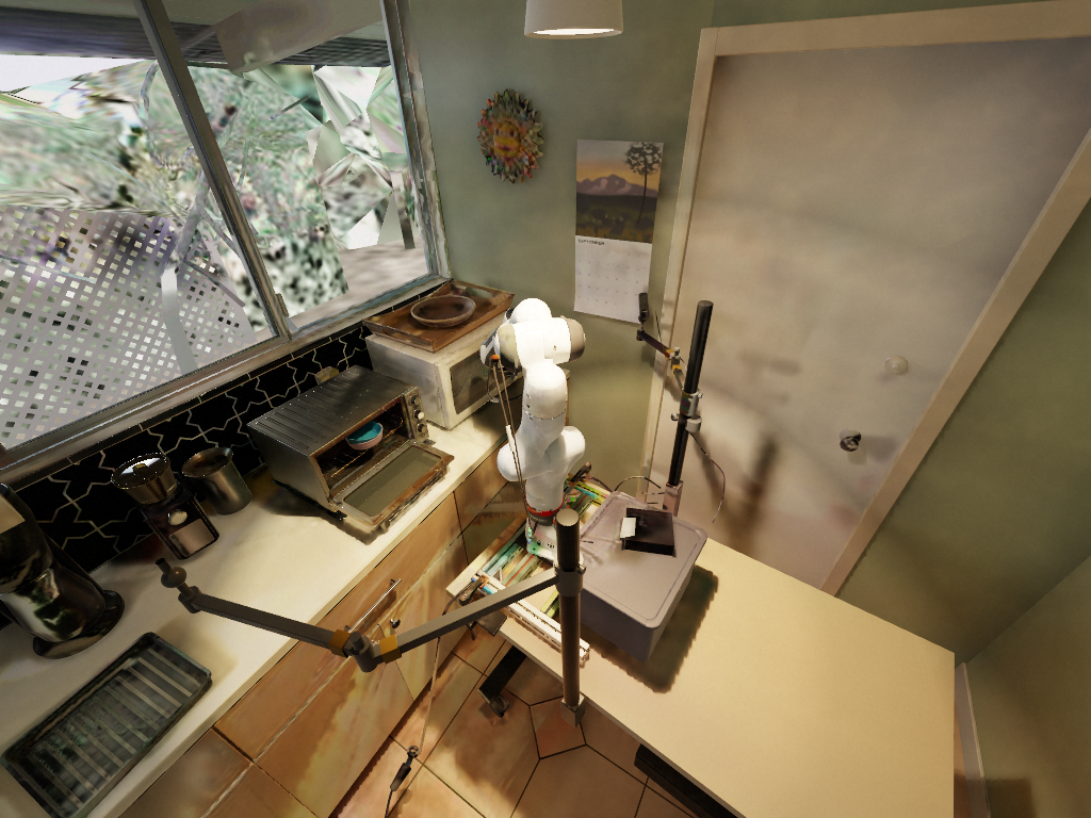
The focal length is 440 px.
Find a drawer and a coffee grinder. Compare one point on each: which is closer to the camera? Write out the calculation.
Drawer: pixel (488, 469), depth ≈ 166.0 cm
Coffee grinder: pixel (181, 519), depth ≈ 118.5 cm
Depths: 118.5 < 166.0
Closer to the camera: coffee grinder
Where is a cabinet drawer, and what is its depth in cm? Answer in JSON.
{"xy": [381, 585], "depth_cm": 131.0}
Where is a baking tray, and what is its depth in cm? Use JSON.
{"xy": [106, 736], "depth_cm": 90.4}
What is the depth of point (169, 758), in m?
0.88
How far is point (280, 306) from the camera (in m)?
1.53
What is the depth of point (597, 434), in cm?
217.7
